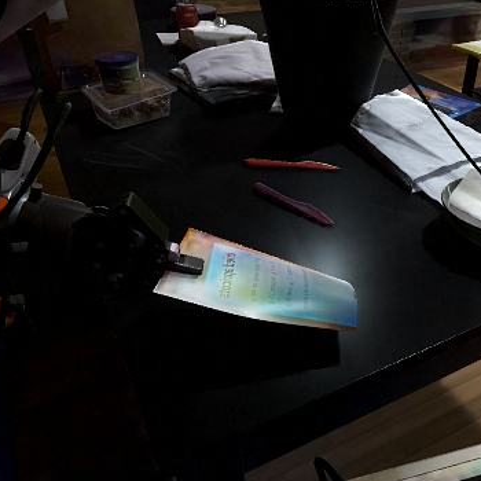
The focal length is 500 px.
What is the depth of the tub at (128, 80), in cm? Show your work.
Actual size ≈ 5.2 cm
Edges: (118, 67), (120, 94)
Size in pixels = √((120 − 118)² + (94 − 67)²) = 27 px
Depth = focal length × actual size ÷ size in pixels = 500 × 5.2 ÷ 27 = 96.3 cm
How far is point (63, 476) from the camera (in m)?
1.226
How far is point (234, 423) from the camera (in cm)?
48.9
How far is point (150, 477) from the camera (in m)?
1.228
